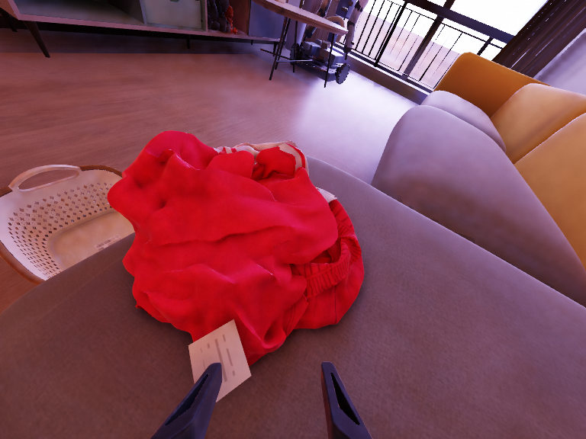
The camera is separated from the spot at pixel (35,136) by 67 centimeters.
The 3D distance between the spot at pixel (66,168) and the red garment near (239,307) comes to 61 centimeters.
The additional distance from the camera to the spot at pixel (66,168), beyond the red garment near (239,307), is 32 centimeters.
